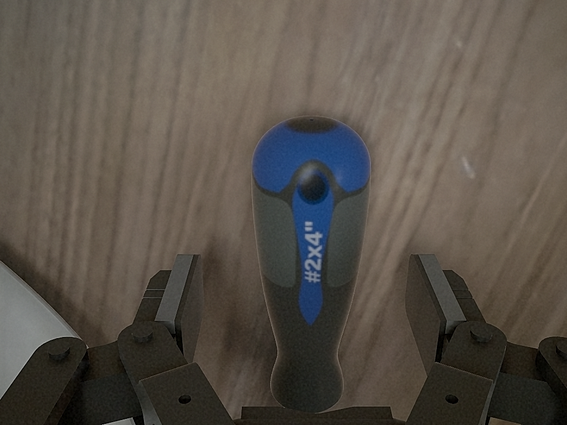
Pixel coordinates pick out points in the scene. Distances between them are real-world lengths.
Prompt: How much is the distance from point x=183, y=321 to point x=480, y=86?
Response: around 121 mm

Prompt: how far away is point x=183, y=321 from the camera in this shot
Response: around 152 mm

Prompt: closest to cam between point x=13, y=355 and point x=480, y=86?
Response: point x=480, y=86

